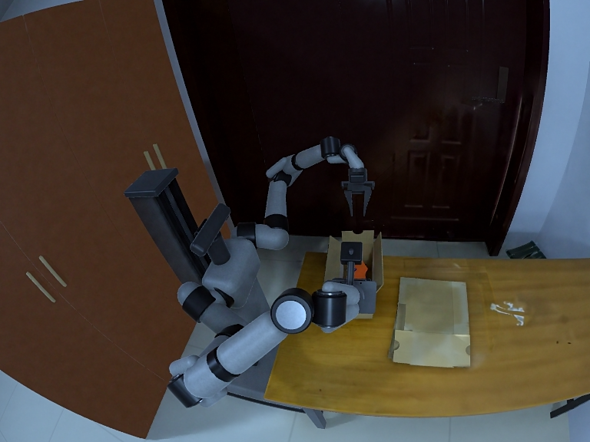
Find the depth of the point at [283, 60].
A: 0.14 m B: 0.64 m C: 0.30 m D: 1.36 m
D
is the camera less than 0.7 m away from the point at [198, 99]
A: No B: Yes
A
What's the depth to the point at [203, 161]?
A: 5.88 m B: 2.63 m C: 3.93 m D: 1.76 m
D
